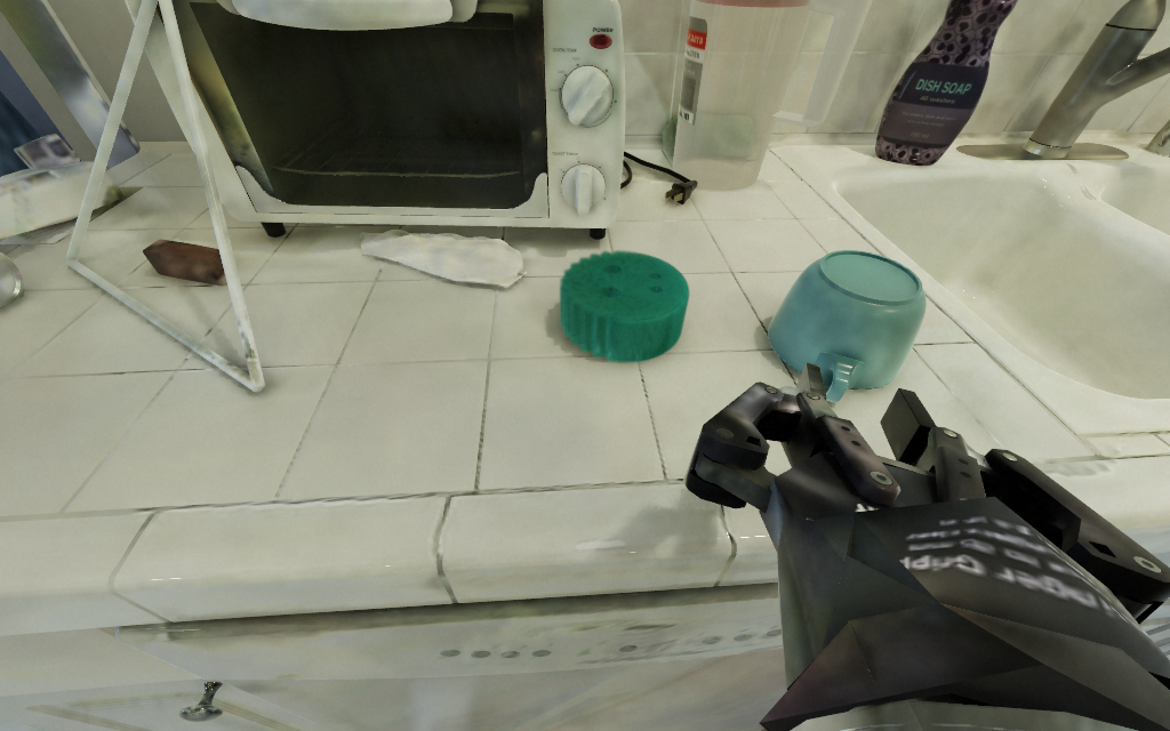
Q1. the green round sponge, width
A1. approximately 98 millimetres

Q2. From the camera, how far is the white hanger?
A2. approximately 406 millimetres

Q3. Determine the distance from the white hanger located at (x=74, y=247) to the faucet located at (x=1113, y=79).
A3. approximately 1215 millimetres

Q4. The teal cup and the purple dish soap bottle: which is further from the camera?
A4. the purple dish soap bottle

